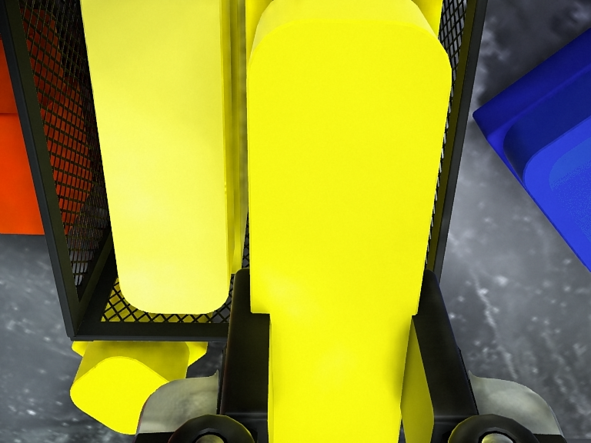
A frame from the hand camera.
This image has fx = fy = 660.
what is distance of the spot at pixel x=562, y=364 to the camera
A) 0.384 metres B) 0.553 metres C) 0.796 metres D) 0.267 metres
D
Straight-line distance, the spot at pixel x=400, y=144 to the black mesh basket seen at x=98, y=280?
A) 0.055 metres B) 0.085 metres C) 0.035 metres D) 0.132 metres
D
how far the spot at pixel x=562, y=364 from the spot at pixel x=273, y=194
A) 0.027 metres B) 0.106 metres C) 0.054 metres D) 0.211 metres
D
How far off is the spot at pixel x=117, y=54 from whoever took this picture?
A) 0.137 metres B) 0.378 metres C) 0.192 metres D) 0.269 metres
A
